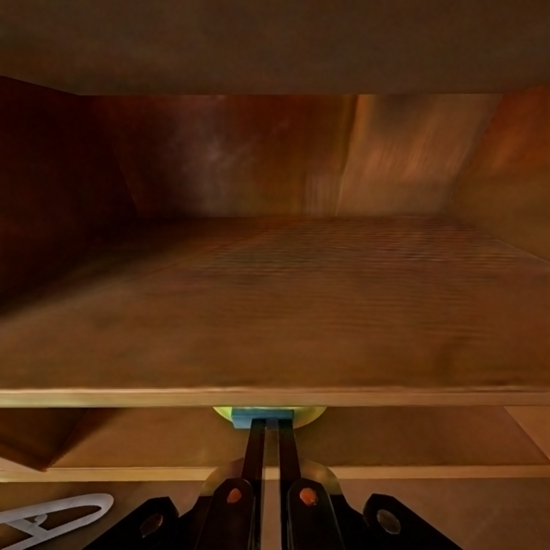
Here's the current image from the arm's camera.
Lateral offset direction of pixel <92, 500> relative to the TCP: left or right?
Left, that's it.

What is the remaining forward travel for the fingers to reach the white clothes hanger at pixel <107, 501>? Round it.
Roughly 4 inches ahead of the tips.

What's the distance between the gripper's fingertips and pixel <18, 516>? Round it.
That's about 9 inches.

What distance separates pixel <92, 500> from the camera? Round it.
Its depth is about 7 inches.

what correction lines the end effector up with the white clothes hanger? horizontal and vertical
Round it.
Shift 6 inches left and 5 inches down.

How should the TCP move vertically in its camera image, up or down, to point straight at pixel <92, 500>?
Direction: down.

